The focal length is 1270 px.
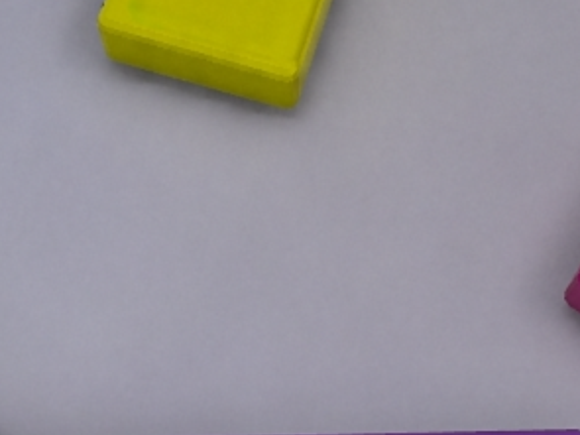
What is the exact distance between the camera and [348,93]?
0.189 meters

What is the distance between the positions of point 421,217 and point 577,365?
30mm

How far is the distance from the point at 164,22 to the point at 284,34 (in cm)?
1.7

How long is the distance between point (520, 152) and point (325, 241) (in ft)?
0.104

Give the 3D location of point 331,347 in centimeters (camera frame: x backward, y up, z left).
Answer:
(-17.7, -1.8, -0.6)

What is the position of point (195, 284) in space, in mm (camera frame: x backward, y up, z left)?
(-180, -9, 13)

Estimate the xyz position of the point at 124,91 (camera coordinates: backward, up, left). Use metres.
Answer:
(-0.189, 0.019, 0.025)

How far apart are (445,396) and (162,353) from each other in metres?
0.039

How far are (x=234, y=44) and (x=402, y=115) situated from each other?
0.092ft

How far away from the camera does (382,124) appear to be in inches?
7.39

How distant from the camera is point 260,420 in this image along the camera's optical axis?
174 mm

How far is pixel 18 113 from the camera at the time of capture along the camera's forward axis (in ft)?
0.617

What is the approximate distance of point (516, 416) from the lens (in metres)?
0.174

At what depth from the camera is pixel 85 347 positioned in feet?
0.579

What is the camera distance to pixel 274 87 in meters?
0.181

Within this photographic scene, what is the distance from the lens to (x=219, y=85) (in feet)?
0.610

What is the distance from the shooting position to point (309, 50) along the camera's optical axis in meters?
0.183

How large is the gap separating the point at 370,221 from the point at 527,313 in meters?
0.026
